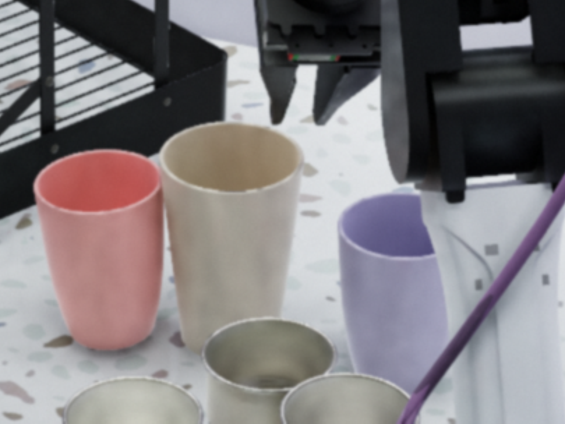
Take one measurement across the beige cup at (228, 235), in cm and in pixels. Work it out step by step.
Physical size ≈ 7.7 cm
Endpoints: (168, 243), (294, 227)
Size in the image = sqrt((294 - 168)^2 + (243 - 227)^2) = 127 px
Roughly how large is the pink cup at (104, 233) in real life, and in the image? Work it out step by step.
Physical size ≈ 12.3 cm
Endpoints: (92, 150), (121, 348)
Size in the image = sqrt((121 - 92)^2 + (348 - 150)^2) = 200 px
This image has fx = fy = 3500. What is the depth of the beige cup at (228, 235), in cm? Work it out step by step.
Depth = focal length * physical size / size in the image = 3500 * 7.7 / 127 = 212.2 cm
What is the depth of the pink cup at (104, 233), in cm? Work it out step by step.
Depth = focal length * physical size / size in the image = 3500 * 12.3 / 200 = 215.2 cm
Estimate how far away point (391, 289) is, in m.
2.061
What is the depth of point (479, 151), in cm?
167.0
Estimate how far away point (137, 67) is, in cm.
242.6
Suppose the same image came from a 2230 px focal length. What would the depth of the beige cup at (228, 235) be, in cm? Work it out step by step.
Depth = focal length * physical size / size in the image = 2230 * 7.7 / 127 = 135.2 cm
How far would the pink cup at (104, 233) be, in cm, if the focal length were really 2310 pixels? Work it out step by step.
Depth = focal length * physical size / size in the image = 2310 * 12.3 / 200 = 142.1 cm
